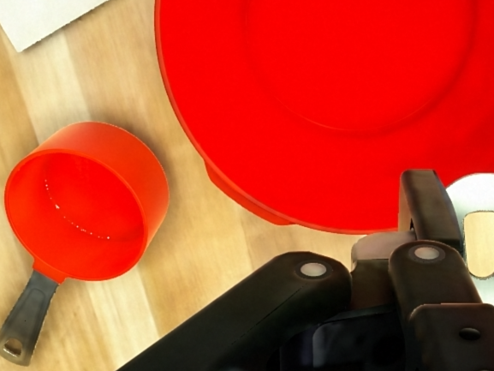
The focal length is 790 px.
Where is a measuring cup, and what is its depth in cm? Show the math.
Position in the image: (96, 213)
Opposite edges: (6, 181), (101, 280)
Span in pixels = √((101 - 6)² + (280 - 181)²) = 137 px
Actual span ≈ 5.6 cm
Depth = focal length × actual span / span in pixels = 790 × 5.6 / 137 = 32.3 cm
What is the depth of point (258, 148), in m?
0.310
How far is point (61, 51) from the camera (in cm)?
34.0
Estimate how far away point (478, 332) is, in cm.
9.8
